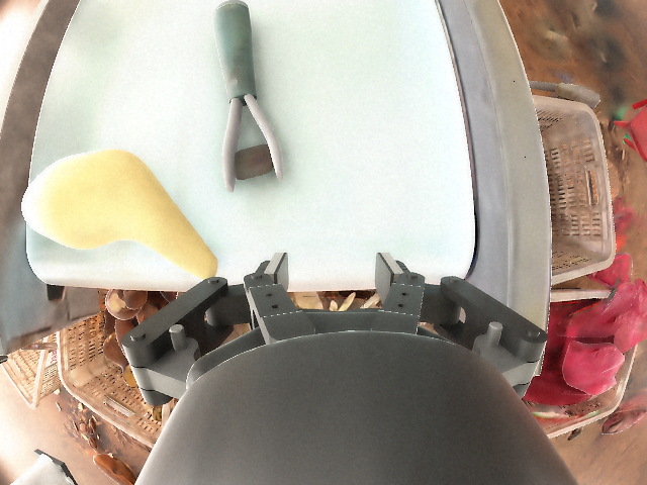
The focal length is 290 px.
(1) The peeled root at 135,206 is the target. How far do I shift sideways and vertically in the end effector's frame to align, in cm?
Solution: 13.3 to the left / 3.8 up
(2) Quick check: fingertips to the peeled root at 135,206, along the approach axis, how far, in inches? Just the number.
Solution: 0.5
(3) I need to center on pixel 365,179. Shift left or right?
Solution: right
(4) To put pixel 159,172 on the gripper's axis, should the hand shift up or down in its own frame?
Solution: up
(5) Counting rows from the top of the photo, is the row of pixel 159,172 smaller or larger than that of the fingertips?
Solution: Smaller
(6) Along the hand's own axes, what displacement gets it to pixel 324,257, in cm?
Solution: 0.5 to the left / 1.2 down / 6.1 forward
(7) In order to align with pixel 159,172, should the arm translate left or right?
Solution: left
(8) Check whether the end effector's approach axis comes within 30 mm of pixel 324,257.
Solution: Yep
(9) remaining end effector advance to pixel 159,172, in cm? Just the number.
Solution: 8.1
